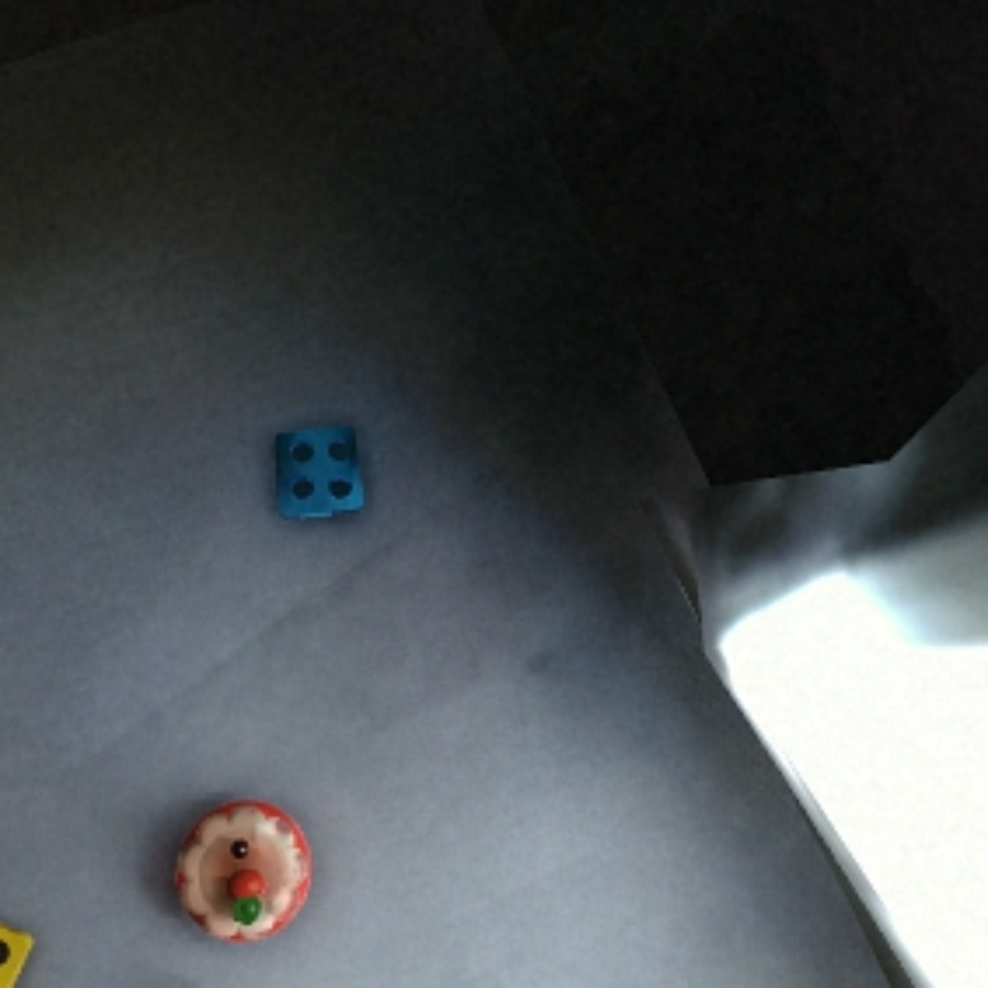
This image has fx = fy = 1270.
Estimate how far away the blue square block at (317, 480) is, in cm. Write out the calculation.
True size ≈ 4.6 cm
Edges: (312, 430), (322, 515)
Size in the image = sqrt((322 - 312)^2 + (515 - 430)^2) = 86 px
Depth = focal length * true size / size in the image = 1270 * 4.6 / 86 = 67.9 cm
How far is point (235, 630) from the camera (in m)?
0.655
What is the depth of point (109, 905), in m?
0.620
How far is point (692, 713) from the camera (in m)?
0.660
